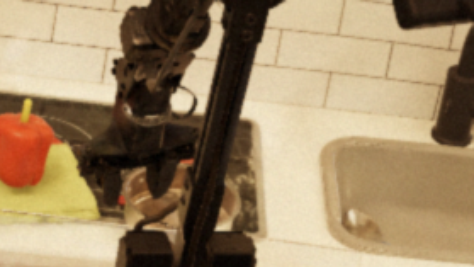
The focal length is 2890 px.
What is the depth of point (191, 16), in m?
2.070
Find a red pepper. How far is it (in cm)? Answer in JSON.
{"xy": [28, 152], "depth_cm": 236.1}
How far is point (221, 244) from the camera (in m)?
2.105
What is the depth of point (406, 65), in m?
2.549
